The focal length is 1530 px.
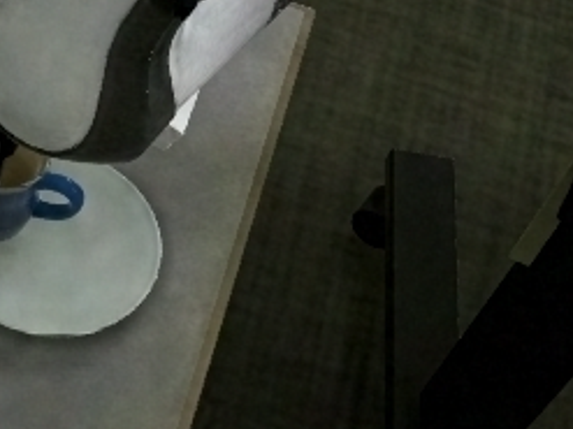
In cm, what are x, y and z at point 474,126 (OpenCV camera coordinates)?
(20.6, -9.7, 171.4)

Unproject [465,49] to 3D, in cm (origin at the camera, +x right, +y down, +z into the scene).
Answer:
(20.3, -18.7, 177.5)

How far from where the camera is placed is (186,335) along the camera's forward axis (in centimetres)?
96.0

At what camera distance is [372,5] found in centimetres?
177.7

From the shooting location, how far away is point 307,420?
1.456 meters

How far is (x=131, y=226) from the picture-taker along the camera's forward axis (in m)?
0.981

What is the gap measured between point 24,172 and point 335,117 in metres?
0.776

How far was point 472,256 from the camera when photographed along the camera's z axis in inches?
63.53

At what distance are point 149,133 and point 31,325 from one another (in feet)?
1.156

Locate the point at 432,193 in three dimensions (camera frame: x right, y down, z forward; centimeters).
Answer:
(14.5, -2.1, 154.5)

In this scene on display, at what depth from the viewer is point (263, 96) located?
3.552 ft

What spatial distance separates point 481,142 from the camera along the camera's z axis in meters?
1.703

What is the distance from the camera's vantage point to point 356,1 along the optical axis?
1775mm

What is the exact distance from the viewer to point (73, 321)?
0.930m
